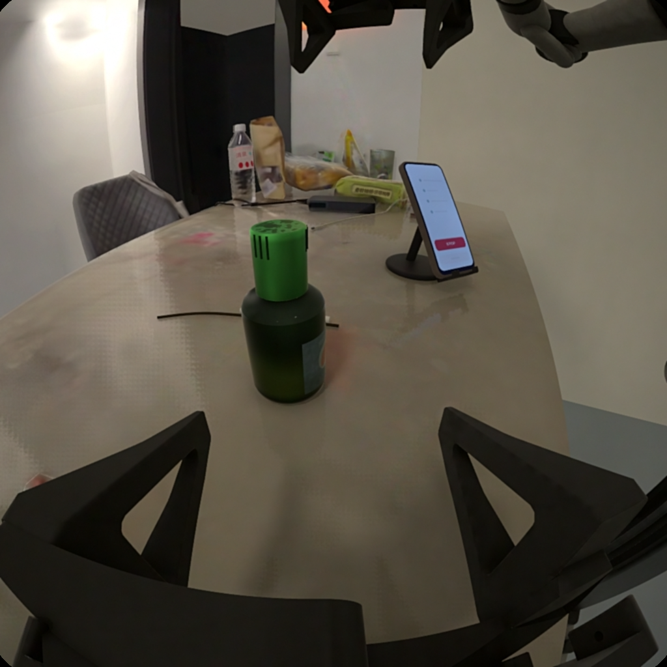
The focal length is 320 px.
Question: which direction should the robot hand go, and how much, to face the green cap at pixel (x=272, y=247) straight on
Report lengths in millimeters.
Answer: Left 29 mm and up 48 mm.

Question: As the gripper's camera sees it, which way, up or down, to aim at the phone at pixel (x=429, y=209)?
Answer: Up.

Question: need to line the fingers up with the dark green bottle at pixel (x=297, y=325), which way, left or right?
Answer: Left.

